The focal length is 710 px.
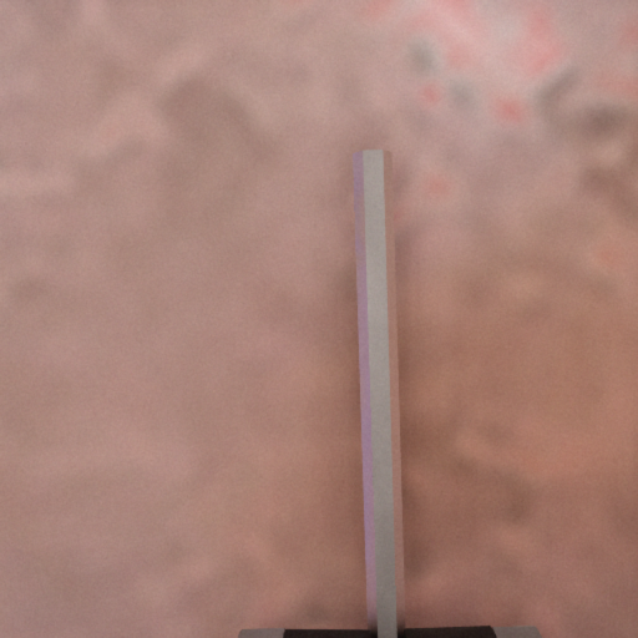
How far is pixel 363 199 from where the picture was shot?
0.074 meters

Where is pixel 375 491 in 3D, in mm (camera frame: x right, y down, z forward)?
(6, 19, 76)

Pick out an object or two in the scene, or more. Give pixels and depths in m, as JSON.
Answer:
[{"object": "silver hex key", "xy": [391, 613], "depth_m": 0.077}]

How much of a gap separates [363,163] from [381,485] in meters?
0.034

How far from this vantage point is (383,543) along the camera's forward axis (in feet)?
0.250

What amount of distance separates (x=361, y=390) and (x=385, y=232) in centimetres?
1.7

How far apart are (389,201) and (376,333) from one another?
0.046 ft

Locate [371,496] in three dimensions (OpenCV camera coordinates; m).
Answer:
(0.006, 0.019, 0.076)

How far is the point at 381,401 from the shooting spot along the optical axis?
75mm

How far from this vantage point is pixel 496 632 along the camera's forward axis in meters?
0.076

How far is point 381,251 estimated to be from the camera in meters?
0.074

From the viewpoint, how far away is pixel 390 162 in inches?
2.96

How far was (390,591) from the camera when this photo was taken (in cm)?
7.7

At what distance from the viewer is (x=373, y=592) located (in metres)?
0.077

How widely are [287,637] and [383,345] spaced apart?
0.033m
